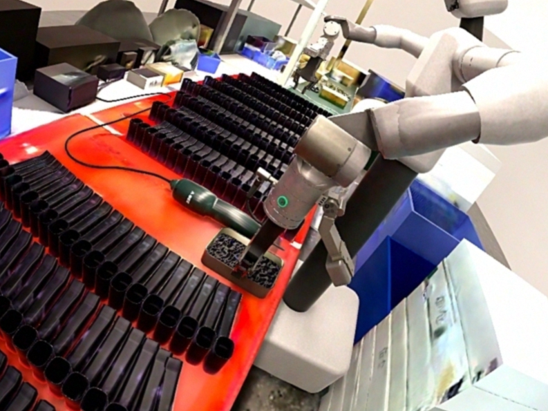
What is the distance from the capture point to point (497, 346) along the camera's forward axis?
549 millimetres

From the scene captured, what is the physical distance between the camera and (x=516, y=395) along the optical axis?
1.764 ft

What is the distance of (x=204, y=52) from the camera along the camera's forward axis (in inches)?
57.66

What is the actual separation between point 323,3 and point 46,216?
63.78 inches

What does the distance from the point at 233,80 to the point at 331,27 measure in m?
0.472

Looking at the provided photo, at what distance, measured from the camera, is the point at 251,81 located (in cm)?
140.9

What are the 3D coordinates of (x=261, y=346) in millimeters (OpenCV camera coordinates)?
(-41, 495, 1067)

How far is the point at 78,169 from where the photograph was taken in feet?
1.844

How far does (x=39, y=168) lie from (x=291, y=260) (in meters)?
0.523

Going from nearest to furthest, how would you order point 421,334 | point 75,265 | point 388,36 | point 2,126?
1. point 75,265
2. point 2,126
3. point 421,334
4. point 388,36

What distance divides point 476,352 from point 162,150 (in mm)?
864

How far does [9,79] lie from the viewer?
0.454 metres

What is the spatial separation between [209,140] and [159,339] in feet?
1.769

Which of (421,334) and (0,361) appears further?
(421,334)

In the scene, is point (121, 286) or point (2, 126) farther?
point (2, 126)

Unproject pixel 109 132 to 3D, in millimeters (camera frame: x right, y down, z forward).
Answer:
(-398, -174, 703)

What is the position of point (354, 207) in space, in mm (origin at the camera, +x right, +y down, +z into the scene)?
(238, 7, 946)

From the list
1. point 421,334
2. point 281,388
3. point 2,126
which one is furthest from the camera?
point 281,388

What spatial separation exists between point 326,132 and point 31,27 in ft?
2.858

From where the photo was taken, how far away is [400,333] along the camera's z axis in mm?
973

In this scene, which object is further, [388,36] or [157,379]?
[388,36]

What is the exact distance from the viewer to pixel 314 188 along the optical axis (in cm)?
38.4

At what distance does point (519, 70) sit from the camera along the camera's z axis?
0.265m
